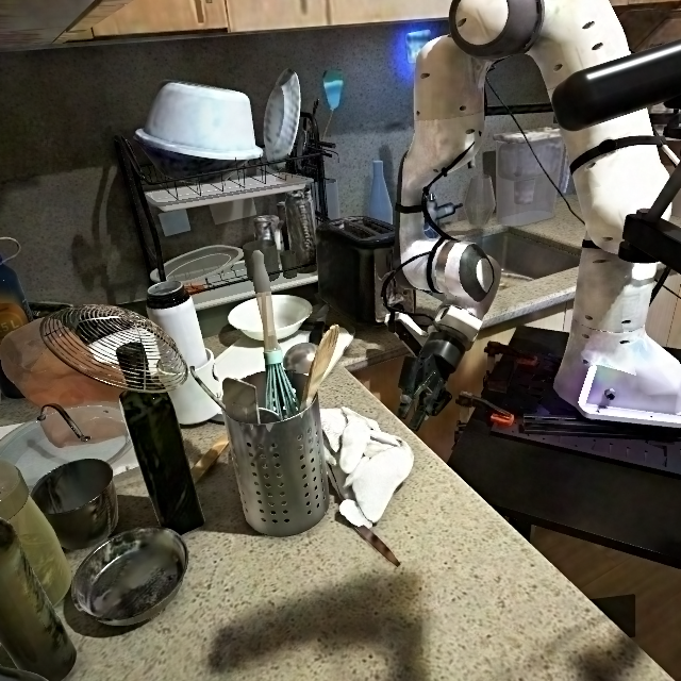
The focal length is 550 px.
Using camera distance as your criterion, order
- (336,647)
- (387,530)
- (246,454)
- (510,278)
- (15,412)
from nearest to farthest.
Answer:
(336,647), (246,454), (387,530), (15,412), (510,278)

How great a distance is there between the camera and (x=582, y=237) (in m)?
1.62

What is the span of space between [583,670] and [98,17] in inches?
28.64

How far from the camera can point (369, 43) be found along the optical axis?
1.47 meters

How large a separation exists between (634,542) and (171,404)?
0.63 metres

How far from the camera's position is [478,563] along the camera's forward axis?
652 mm

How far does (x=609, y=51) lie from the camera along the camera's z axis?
2.350 feet

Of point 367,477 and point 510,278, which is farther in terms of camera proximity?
point 510,278

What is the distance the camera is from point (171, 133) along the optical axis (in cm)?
112.2

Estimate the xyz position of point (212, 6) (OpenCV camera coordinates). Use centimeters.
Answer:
(-23.7, -61.6, 102.0)

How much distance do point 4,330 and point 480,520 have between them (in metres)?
0.86

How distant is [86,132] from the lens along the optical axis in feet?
4.11

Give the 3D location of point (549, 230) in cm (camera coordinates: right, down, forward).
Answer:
(64.3, -33.9, 169.9)

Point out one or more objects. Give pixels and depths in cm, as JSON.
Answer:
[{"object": "white cloth", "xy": [358, 467], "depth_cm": 73.9}, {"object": "shallow steel dish", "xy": [111, 577], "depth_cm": 67.3}, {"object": "white plastic tub", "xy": [214, 126], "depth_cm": 112.6}, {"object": "wire skimmer", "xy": [123, 311], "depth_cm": 59.9}, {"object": "steel utensil holder", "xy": [304, 422], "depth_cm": 64.7}, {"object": "dish rack", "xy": [212, 196], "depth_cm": 120.5}]

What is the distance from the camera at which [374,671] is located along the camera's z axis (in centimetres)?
54.9

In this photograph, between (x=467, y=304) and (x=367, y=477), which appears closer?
(x=367, y=477)

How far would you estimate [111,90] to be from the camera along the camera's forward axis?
1.24m

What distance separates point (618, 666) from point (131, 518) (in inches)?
23.77
